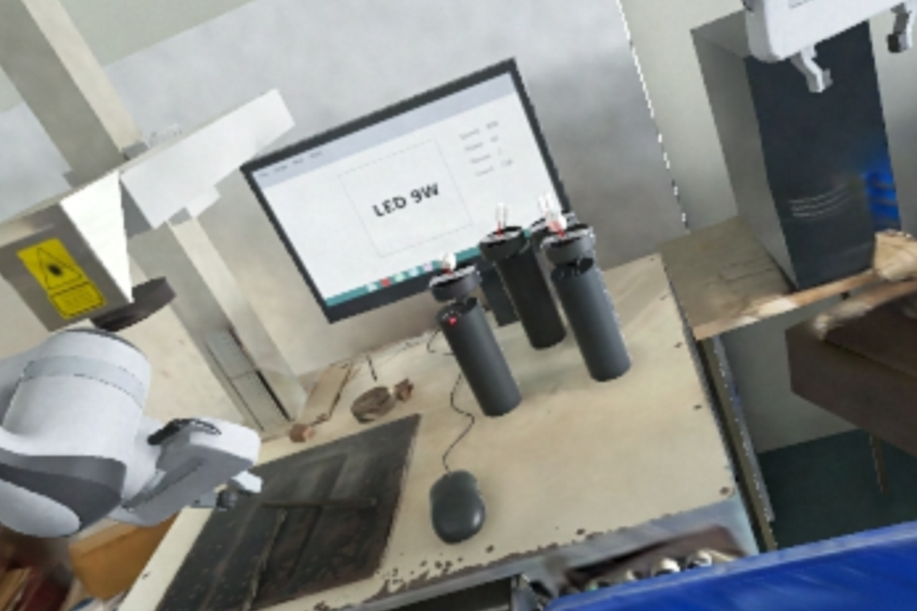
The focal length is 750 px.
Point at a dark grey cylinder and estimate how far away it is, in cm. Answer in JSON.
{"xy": [578, 280], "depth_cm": 92.5}
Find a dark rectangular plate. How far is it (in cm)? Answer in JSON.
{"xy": [317, 475], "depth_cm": 104.8}
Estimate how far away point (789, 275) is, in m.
1.153
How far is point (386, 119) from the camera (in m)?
1.072
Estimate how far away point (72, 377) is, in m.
0.619
